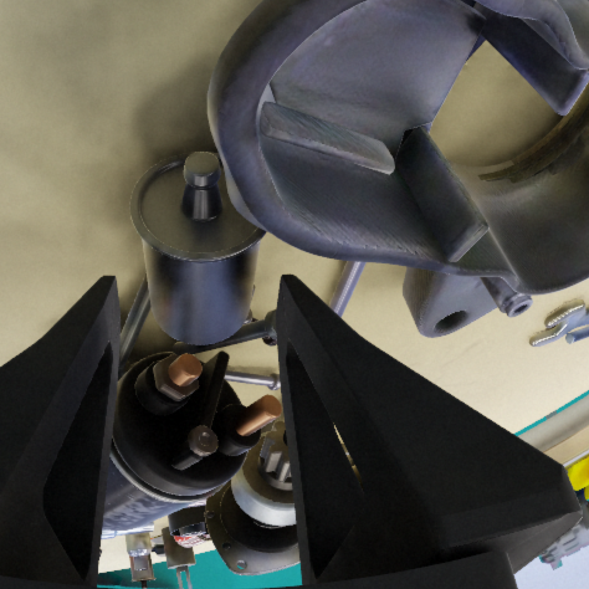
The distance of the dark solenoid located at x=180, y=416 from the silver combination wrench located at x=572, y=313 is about 21.1cm.
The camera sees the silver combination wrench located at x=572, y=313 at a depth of 26.0cm.
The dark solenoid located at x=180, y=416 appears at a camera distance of 15.2cm.
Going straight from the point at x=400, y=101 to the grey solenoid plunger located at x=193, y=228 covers 4.4cm.
